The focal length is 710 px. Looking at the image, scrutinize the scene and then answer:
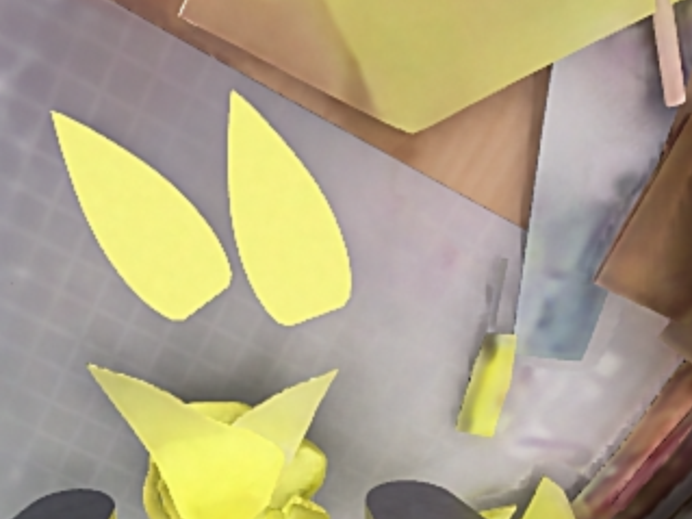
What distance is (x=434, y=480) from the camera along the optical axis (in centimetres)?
20.1

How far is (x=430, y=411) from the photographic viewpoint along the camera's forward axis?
7.76 inches

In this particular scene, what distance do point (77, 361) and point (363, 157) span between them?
92mm

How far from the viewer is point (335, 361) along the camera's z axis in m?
0.19

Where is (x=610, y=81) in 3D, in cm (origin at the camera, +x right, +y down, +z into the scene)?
(5.9, -3.9, 18.1)

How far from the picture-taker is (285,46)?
17.2 cm

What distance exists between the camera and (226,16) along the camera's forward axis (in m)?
0.17

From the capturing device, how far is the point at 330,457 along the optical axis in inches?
7.71

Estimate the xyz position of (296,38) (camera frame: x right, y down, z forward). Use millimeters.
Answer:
(-13, -50, 172)

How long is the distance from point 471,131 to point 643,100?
0.04m

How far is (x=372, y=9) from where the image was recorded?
170 mm

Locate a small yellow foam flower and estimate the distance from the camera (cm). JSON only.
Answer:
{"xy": [270, 463], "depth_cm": 16.4}

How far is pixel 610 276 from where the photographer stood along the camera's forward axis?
0.19 meters
